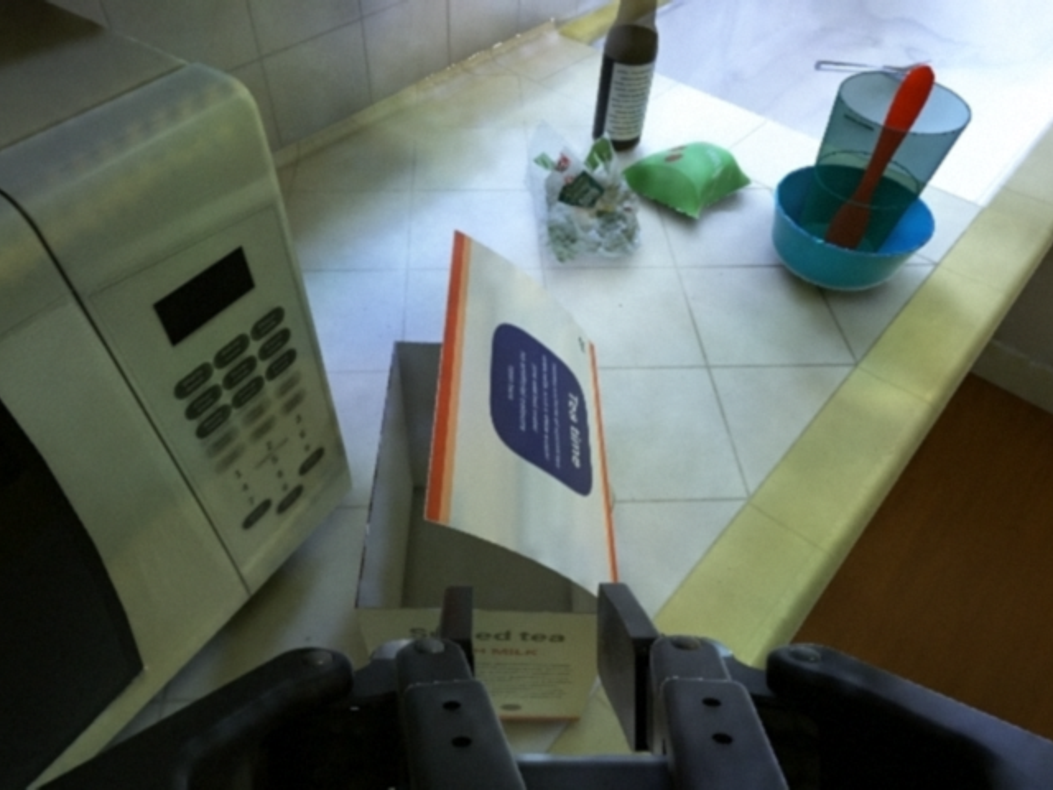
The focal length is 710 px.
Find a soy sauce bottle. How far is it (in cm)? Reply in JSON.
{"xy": [634, 46], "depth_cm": 59.8}
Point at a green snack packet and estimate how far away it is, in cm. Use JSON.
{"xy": [714, 173], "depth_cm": 61.8}
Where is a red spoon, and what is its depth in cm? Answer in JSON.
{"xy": [899, 116], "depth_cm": 51.8}
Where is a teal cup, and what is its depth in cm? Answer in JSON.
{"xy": [846, 165], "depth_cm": 50.0}
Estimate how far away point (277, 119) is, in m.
0.632
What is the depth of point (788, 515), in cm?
42.4
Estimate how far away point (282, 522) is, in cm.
35.3
